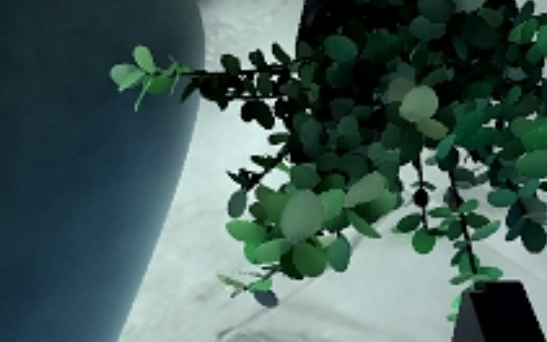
<question>If I'm looking through this camera, how far away is the surface at (395, 317)? Reply in plain English.</question>
<answer>In camera coordinates, the surface at (395, 317) has a depth of 19.5 inches.</answer>
<question>The surface at (369, 68) — depth? Reply in plain English.</question>
<answer>The photo places the surface at (369, 68) at a depth of 9.7 inches.</answer>
<question>Between the green leafy plant at (429, 45) and the surface at (307, 19), what's closest to the camera? Reply in plain English.</question>
<answer>Comparing the green leafy plant at (429, 45) with the surface at (307, 19), the nearer to the camera is the green leafy plant at (429, 45).</answer>
